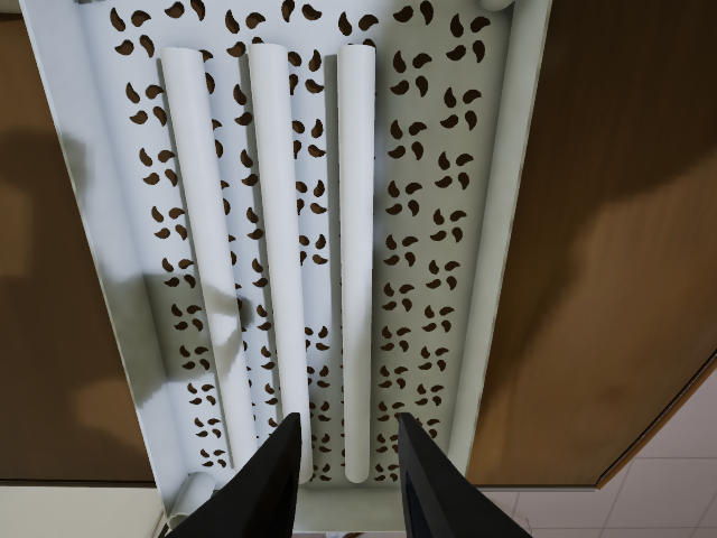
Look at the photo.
1. How far is the surface at [512, 178] from where the picture was taken?
0.155 m
2. Which of the surface at [308, 456] and the surface at [439, 85] is at the front, depth-wise?
the surface at [439, 85]
3. Check which of the surface at [413, 464] and the white rod at [356, 210] is farther from the camera.
the white rod at [356, 210]
4. Of the two, the surface at [323, 461] and the surface at [77, 38], which is closest to the camera?
the surface at [77, 38]
